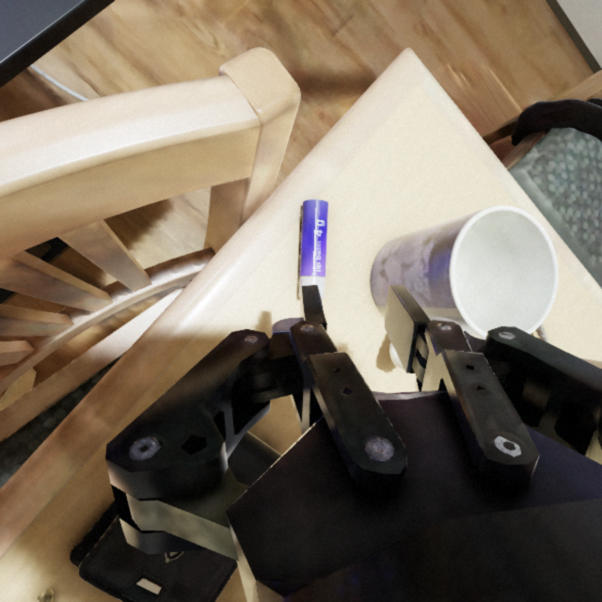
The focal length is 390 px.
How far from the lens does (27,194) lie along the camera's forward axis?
0.15 m

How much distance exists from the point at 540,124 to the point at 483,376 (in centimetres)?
91.8

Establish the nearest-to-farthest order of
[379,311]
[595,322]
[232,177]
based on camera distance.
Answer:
[232,177] < [379,311] < [595,322]

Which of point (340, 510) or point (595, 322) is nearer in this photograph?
point (340, 510)

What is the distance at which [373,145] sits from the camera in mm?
299

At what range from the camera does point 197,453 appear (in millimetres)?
80

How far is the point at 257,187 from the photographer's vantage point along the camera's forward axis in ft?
0.81

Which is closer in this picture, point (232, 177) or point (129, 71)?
point (232, 177)

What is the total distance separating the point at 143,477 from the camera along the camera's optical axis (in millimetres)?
77

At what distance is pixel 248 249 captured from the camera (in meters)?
0.27

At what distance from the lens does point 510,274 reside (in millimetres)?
262

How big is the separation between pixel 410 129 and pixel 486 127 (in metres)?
1.21

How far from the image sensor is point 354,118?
29.7cm

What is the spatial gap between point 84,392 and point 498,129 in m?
1.07

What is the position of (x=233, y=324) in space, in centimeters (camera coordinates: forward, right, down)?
(26.6, -4.5, 1.6)

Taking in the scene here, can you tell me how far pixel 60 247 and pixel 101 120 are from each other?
0.80m

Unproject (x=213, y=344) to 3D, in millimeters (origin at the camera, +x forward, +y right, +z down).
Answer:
(262, -58, 29)
